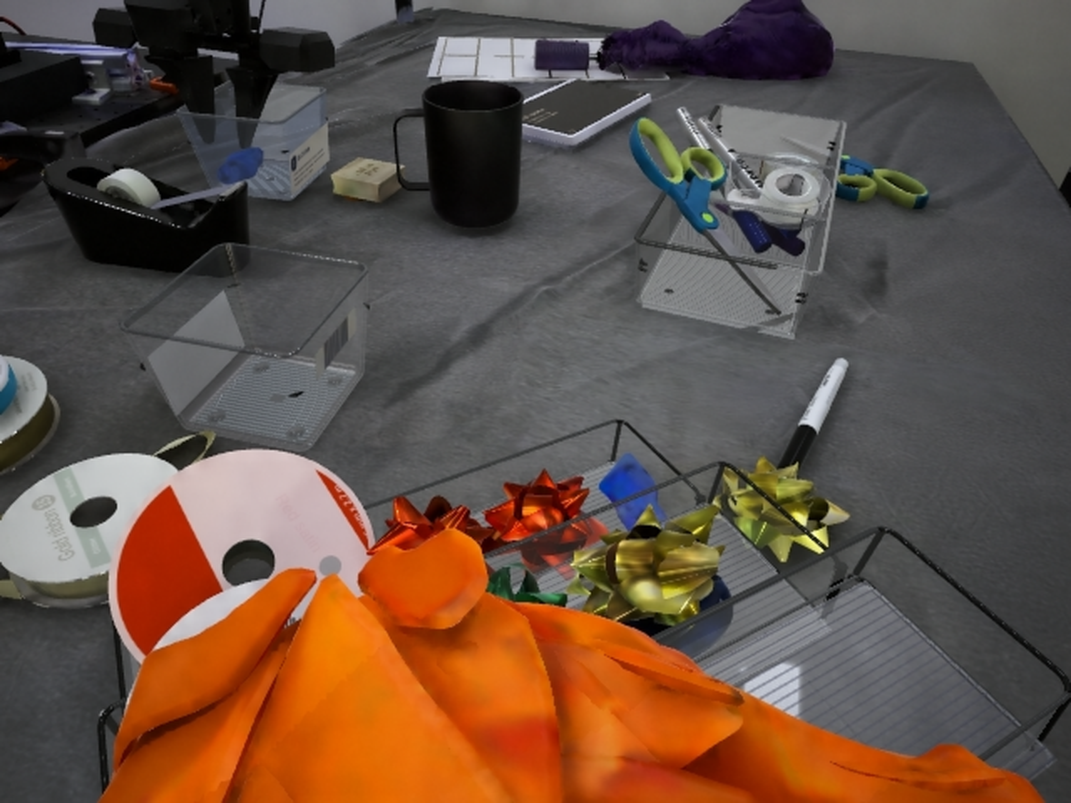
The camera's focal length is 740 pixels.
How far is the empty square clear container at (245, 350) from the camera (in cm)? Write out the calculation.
Actual size ≈ 13.2 cm
Opposite edges: (118, 325), (364, 361)
Size in the image = √((364 − 118)² + (361 − 325)²) = 249 px
Depth = focal length × actual size ÷ size in the image = 740 × 13.2 ÷ 249 = 39.2 cm
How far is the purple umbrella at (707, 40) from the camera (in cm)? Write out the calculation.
Actual size ≈ 40.8 cm
Opposite edges: (535, 40), (832, 40)
Size in the image = 832 − 535 = 297 px
Depth = focal length × actual size ÷ size in the image = 740 × 40.8 ÷ 297 = 101.7 cm
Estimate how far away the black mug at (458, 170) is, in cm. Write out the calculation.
Actual size ≈ 12.5 cm
Opposite edges: (458, 80), (458, 227)
Size in the image = 227 − 80 = 147 px
Depth = focal length × actual size ÷ size in the image = 740 × 12.5 ÷ 147 = 62.9 cm
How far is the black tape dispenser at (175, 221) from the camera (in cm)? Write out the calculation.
Actual size ≈ 14.3 cm
Opposite edges: (55, 205), (249, 232)
Size in the image = √((249 − 55)² + (232 − 205)²) = 196 px
Depth = focal length × actual size ÷ size in the image = 740 × 14.3 ÷ 196 = 54.0 cm
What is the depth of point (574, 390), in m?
0.472
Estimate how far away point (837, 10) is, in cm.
114.8
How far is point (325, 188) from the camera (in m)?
0.708
